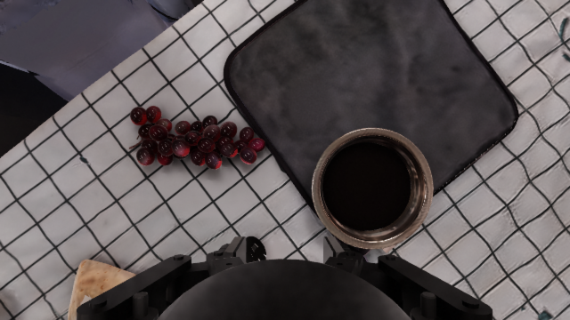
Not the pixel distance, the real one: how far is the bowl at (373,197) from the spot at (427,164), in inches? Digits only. 3
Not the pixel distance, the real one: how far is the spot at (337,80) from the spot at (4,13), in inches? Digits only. 17
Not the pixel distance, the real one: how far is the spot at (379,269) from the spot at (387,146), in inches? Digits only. 9
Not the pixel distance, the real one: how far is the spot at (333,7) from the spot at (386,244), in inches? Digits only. 11
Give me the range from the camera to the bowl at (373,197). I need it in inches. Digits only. 14
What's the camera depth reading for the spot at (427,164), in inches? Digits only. 13
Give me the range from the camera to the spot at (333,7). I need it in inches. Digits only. 14
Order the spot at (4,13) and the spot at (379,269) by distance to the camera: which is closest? spot at (379,269)
